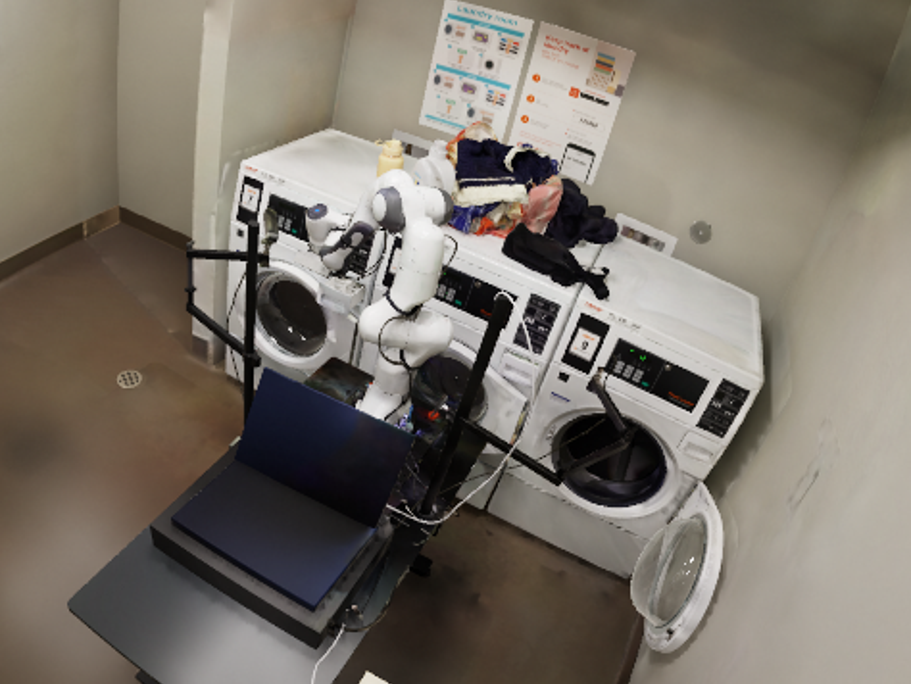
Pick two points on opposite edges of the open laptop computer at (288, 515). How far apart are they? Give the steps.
Physical span ≈ 44.8 cm
Edge pixels: (251, 576), (355, 407)
Span in the image = √((355 - 251)² + (576 - 407)²) = 198 px
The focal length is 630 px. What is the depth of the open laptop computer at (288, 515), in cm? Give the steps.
Depth = focal length × physical span / span in the image = 630 × 44.8 / 198 = 142.5 cm
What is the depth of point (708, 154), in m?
2.269
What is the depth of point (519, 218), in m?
2.198
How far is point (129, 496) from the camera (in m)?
2.386
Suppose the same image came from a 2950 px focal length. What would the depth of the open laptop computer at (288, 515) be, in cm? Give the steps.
Depth = focal length × physical span / span in the image = 2950 × 44.8 / 198 = 667.5 cm
